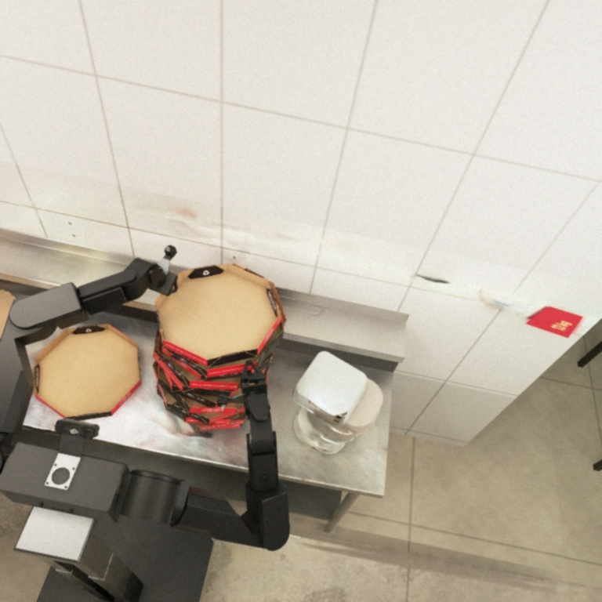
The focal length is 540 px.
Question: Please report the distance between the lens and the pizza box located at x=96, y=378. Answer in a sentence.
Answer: The z-distance from the camera to the pizza box located at x=96, y=378 is 6.3 ft.

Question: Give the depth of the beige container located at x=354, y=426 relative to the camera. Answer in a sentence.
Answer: Along the camera's viewing axis, the beige container located at x=354, y=426 is 5.7 ft out.

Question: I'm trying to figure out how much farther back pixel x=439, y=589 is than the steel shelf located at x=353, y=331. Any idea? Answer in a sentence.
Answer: From the camera, pixel x=439, y=589 is more distant than the steel shelf located at x=353, y=331 by 1.6 ft.

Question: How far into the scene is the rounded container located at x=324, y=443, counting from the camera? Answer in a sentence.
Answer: The camera is separated from the rounded container located at x=324, y=443 by 6.0 ft.

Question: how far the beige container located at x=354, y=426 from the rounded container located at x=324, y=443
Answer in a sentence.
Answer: A string stretched from the beige container located at x=354, y=426 to the rounded container located at x=324, y=443 would measure 0.5 ft.

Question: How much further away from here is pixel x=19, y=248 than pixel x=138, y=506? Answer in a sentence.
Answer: How much farther pixel x=19, y=248 is than pixel x=138, y=506 from the camera: 2.6 ft.

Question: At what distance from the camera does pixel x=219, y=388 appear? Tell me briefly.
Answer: The distance between the lens and pixel x=219, y=388 is 5.3 ft.

